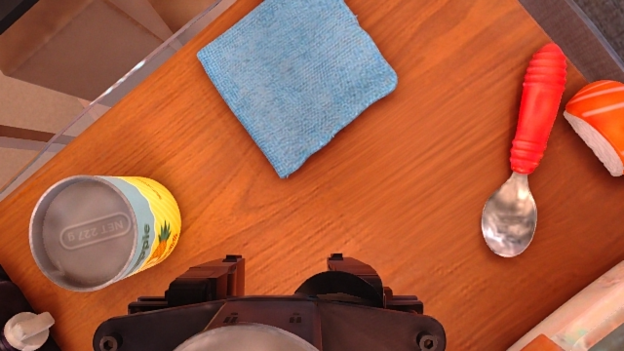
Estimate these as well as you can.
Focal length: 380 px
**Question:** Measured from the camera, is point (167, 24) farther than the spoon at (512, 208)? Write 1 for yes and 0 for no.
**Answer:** 1

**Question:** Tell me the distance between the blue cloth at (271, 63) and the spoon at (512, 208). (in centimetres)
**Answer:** 18.1 centimetres.

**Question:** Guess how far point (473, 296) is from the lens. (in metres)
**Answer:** 0.245 metres.

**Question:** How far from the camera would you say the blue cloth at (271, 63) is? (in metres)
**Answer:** 0.253 metres.

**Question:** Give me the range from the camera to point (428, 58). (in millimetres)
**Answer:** 250 millimetres.

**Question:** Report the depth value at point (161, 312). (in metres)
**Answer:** 0.110 metres.

